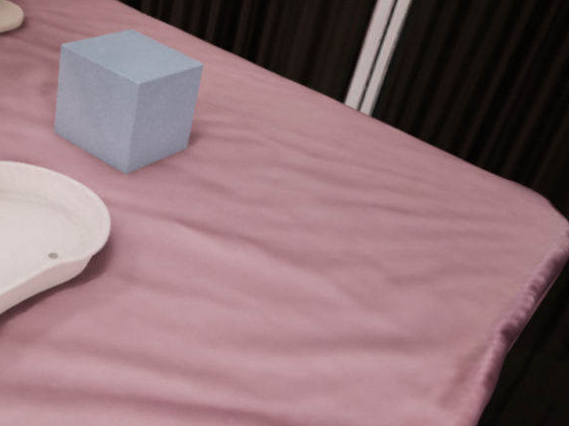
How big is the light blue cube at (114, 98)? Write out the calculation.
Actual size ≈ 9.8 cm
Endpoints: (57, 87), (193, 114)
Size in pixels = sqrt((193 - 57)^2 + (114 - 87)^2) = 139 px
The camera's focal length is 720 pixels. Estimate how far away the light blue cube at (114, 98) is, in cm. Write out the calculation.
Distance from the camera = focal length * actual size / size in pixels = 720 * 9.8 / 139 = 50.8 cm
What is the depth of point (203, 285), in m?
0.409
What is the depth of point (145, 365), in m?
0.349
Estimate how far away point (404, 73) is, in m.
1.064
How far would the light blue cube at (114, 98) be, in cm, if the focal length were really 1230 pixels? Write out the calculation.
Distance from the camera = focal length * actual size / size in pixels = 1230 * 9.8 / 139 = 86.7 cm
